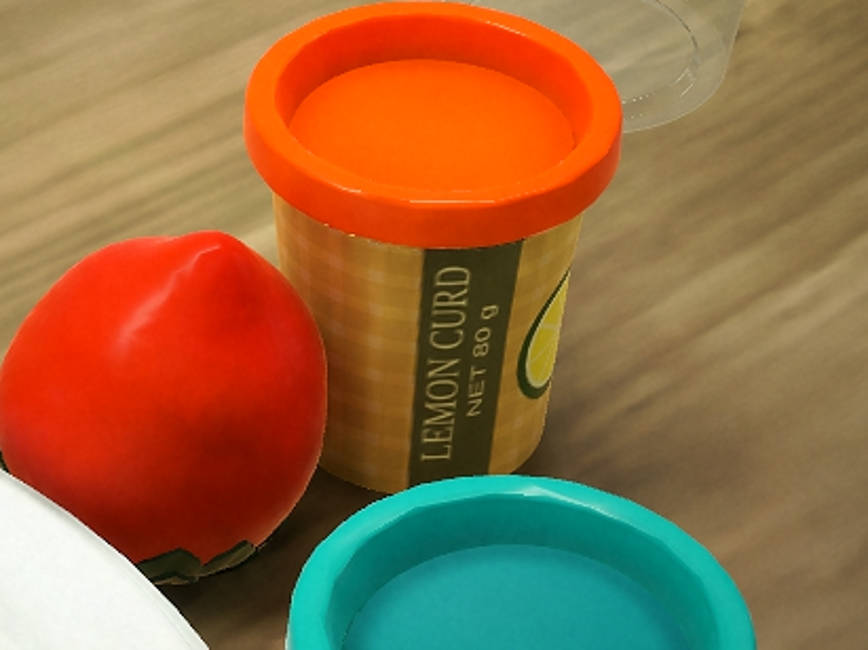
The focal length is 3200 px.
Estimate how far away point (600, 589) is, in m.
0.360
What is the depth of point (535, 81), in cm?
44.8
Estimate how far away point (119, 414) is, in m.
0.410
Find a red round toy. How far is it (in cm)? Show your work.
Pixel: (189, 397)
Opposite edges: (43, 295), (303, 493)
Size in the image = sqrt((303 - 43)**2 + (493 - 295)**2) = 327 px
True size ~ 4.4 cm
Distance from the camera = focal length * true size / size in the image = 3200 * 4.4 / 327 = 43.1 cm
